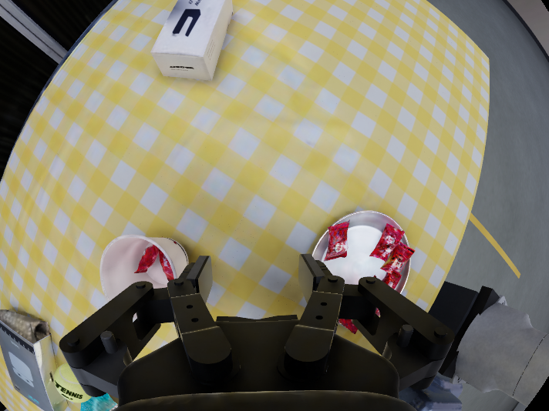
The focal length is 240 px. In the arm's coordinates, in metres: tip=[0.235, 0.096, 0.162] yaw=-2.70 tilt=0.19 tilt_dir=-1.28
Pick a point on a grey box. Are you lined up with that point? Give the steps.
Grey box: pixel (26, 339)
Where the gripper would land: (251, 245)
Offset right in the image ≈ -0.341 m
Offset up in the image ≈ -0.158 m
Image right, in the arm's axes = (cos(yaw), sin(yaw)) = (cos(-2.70), sin(-2.70)) = (-0.904, -0.427)
Image up, in the arm's axes = (-sin(yaw), cos(yaw)) = (0.427, -0.904)
Move = offset right · image right + offset up · image up = -0.341 · (-0.904, -0.427) + (-0.158) · (0.427, -0.904) = (0.241, 0.288) m
Target = tip + move = (0.235, 0.096) + (0.241, 0.288) = (0.476, 0.384) m
Length of the move = √(0.241² + 0.288²) = 0.376 m
Lined up (within 0.02 m)? 0.376 ≥ 0.02, so no
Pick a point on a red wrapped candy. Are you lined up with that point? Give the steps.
Red wrapped candy: pixel (336, 249)
Where the gripper would land: (251, 245)
Offset right in the image ≈ 0.092 m
Offset up in the image ≈ -0.006 m
Image right, in the arm's axes = (cos(yaw), sin(yaw)) = (cos(-2.70), sin(-2.70)) = (-0.904, -0.427)
Image up, in the arm's axes = (-sin(yaw), cos(yaw)) = (0.427, -0.904)
Move = offset right · image right + offset up · image up = 0.092 · (-0.904, -0.427) + (-0.006) · (0.427, -0.904) = (-0.086, -0.034) m
Target = tip + move = (0.235, 0.096) + (-0.086, -0.034) = (0.149, 0.062) m
Length of the move = √((-0.086)² + (-0.034)²) = 0.092 m
Lined up (within 0.02 m)? 0.092 ≥ 0.02, so no
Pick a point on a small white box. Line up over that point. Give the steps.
Small white box: pixel (185, 32)
Where the gripper would land: (251, 245)
Offset right in the image ≈ -0.070 m
Offset up in the image ≈ 0.238 m
Image right, in the arm's axes = (cos(yaw), sin(yaw)) = (cos(-2.70), sin(-2.70)) = (-0.904, -0.427)
Image up, in the arm's axes = (-sin(yaw), cos(yaw)) = (0.427, -0.904)
Move = offset right · image right + offset up · image up = -0.070 · (-0.904, -0.427) + 0.238 · (0.427, -0.904) = (0.165, -0.185) m
Target = tip + move = (0.235, 0.096) + (0.165, -0.185) = (0.400, -0.089) m
Length of the move = √(0.165² + (-0.185)²) = 0.248 m
Already lined up (within 0.02 m)? 0.248 ≥ 0.02, so no
